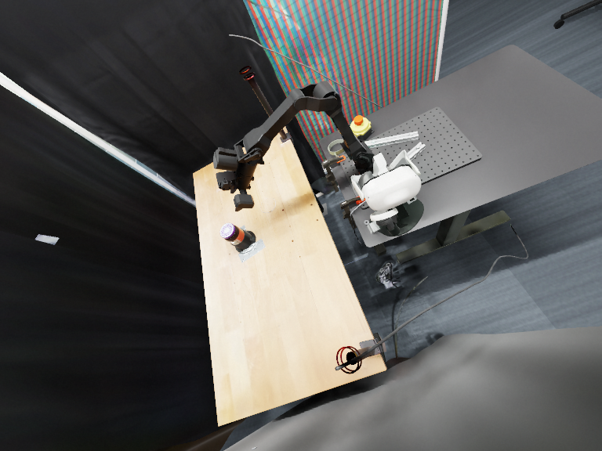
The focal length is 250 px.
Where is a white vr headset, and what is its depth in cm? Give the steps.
Pixel: (394, 191)
Edges: (360, 198), (413, 163)
Size in the image = sqrt((413 - 360)^2 + (198 - 163)^2) = 64 px
Real size: about 19.2 cm
Distance from the camera = focal length * real size / size in the image = 250 * 19.2 / 64 = 75.0 cm
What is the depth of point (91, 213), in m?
1.034
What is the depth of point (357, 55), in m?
1.389
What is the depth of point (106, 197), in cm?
114.6
